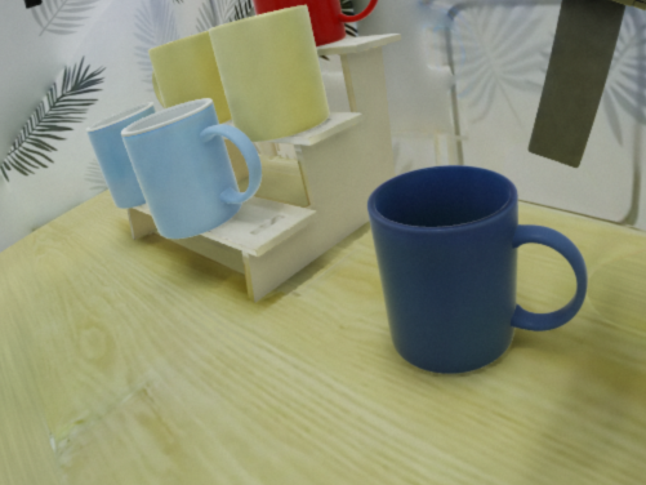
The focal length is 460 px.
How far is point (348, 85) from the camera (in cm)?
37.4
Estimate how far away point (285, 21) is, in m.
0.294
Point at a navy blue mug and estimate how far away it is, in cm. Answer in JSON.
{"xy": [418, 219], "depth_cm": 28.3}
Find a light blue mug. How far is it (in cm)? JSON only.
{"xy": [192, 156], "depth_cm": 32.6}
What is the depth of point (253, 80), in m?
0.310
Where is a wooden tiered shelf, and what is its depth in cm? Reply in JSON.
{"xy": [350, 146], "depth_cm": 38.9}
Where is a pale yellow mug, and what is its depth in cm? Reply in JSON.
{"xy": [283, 71], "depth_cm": 31.0}
